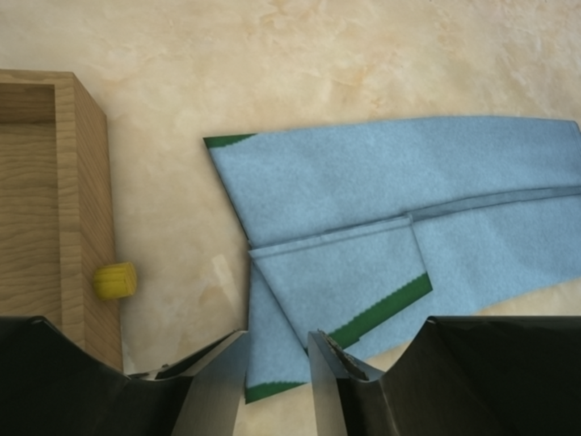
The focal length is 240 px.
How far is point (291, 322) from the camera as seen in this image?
0.502ft

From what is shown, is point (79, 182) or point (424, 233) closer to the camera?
point (79, 182)

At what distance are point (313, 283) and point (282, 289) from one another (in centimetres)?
2.1

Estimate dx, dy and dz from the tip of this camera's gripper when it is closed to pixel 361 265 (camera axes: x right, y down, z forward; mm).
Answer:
(57, -21, 48)

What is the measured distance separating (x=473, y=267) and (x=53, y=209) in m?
0.311

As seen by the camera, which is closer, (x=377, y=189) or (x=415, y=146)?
(x=377, y=189)

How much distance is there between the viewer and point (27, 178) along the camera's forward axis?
142 mm

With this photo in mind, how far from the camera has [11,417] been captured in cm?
2.2

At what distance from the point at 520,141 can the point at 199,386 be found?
0.365 m

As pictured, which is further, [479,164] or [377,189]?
[479,164]

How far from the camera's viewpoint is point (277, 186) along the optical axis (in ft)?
0.581

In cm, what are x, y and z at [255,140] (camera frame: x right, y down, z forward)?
(-2.6, -5.8, 18.0)

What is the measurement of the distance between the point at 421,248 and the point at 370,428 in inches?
7.04

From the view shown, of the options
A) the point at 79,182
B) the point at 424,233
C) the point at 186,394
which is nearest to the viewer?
the point at 186,394

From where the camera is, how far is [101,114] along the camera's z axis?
0.509 ft

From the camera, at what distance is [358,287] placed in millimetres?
168

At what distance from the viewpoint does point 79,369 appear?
2.9 centimetres

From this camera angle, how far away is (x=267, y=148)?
0.181m

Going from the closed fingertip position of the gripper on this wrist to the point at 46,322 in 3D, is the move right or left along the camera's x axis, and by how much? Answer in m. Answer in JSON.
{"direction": "left", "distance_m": 0.019}

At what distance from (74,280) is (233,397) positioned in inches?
3.49

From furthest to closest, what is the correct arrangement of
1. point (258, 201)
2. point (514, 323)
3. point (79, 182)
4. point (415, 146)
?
point (415, 146) > point (258, 201) > point (79, 182) > point (514, 323)

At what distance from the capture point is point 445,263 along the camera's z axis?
0.200 m

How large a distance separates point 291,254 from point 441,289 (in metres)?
0.131

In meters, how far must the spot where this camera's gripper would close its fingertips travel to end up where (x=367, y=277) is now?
0.079

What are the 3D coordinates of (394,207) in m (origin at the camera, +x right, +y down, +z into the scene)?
(0.087, -0.009, 0.201)

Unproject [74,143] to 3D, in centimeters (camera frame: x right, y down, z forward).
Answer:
(-10.9, -3.8, 12.1)

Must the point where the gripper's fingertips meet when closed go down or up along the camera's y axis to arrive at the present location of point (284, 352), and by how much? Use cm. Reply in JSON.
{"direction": "down", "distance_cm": 3.2}
